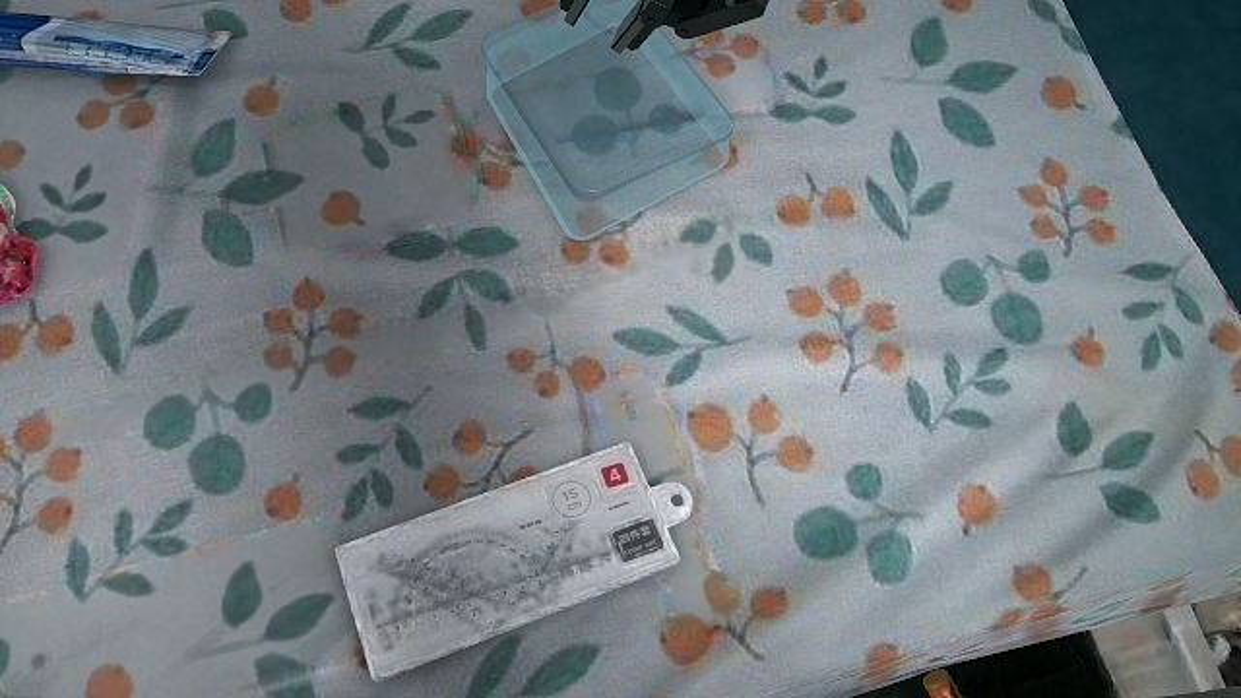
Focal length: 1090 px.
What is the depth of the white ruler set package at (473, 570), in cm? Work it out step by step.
Real size ≈ 19.7 cm
Edge pixels: (353, 616), (688, 490)
Size in pixels = √((688 - 353)² + (616 - 490)²) = 358 px
Depth = focal length · real size / size in pixels = 1090 · 19.7 / 358 = 60.0 cm
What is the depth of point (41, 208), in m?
0.69
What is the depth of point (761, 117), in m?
0.73
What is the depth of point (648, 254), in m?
0.69
